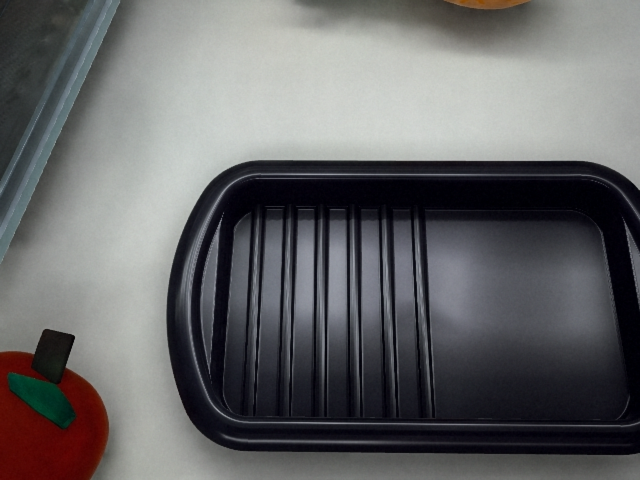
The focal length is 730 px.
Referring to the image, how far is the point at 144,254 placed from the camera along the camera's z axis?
16.02 inches

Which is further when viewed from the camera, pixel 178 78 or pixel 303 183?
pixel 178 78

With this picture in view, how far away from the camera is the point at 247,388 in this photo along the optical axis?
371mm

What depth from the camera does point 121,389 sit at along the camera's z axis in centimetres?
37.7

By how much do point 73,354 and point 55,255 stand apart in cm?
5.9

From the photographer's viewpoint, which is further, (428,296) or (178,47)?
(178,47)

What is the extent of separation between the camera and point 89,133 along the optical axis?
0.439 m

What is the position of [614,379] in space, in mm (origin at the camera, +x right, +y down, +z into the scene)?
(149, 71, 371)

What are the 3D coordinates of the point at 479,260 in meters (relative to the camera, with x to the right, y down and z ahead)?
(0.087, 0.011, 0.400)

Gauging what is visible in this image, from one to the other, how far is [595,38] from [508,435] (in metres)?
0.265

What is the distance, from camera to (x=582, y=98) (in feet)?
1.453

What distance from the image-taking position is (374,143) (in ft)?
1.420

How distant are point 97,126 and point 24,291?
108mm

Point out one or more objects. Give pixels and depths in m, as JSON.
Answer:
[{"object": "oven tray", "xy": [517, 327], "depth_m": 0.384}]

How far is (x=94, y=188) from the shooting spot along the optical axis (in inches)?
16.69

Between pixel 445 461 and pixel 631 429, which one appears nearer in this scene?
pixel 631 429

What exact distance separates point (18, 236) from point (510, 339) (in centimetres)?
27.6

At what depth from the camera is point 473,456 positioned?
36.1cm
